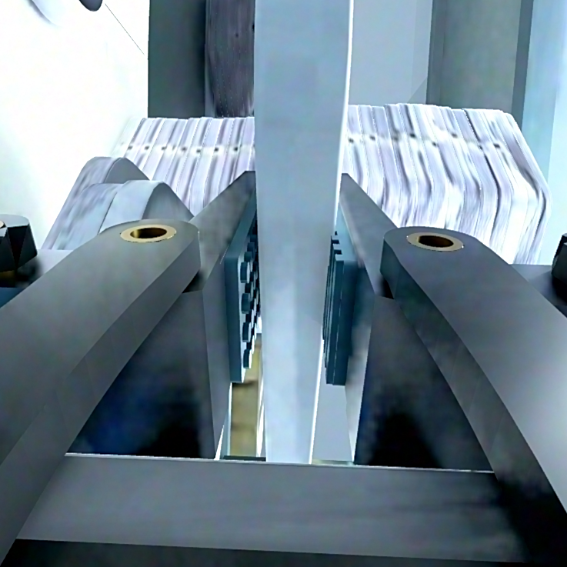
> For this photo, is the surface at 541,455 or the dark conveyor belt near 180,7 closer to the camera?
surface at 541,455
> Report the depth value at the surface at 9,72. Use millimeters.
270
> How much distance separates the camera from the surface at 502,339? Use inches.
1.1
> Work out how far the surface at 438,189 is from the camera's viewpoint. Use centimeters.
33.6
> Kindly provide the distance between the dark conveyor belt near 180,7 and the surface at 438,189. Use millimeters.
549
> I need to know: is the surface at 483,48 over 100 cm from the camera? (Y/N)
N
